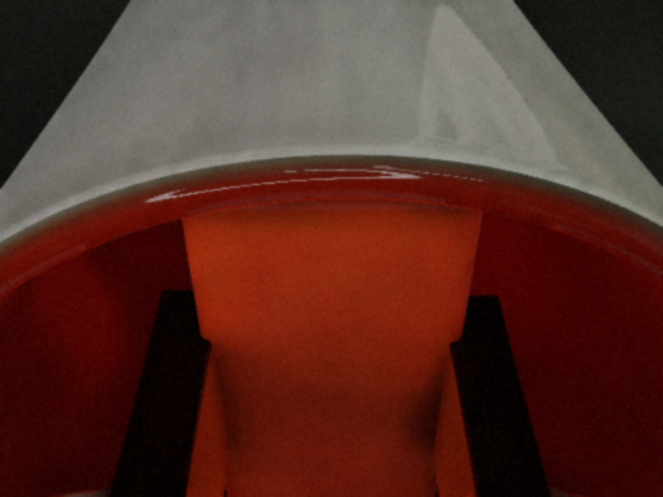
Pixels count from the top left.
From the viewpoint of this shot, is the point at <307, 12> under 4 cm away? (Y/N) N
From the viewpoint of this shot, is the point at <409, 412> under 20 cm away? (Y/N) Y
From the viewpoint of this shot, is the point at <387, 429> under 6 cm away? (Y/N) N
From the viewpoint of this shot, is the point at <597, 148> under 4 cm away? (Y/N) N
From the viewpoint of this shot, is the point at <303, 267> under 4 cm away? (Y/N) N
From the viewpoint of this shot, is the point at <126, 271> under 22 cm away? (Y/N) Y
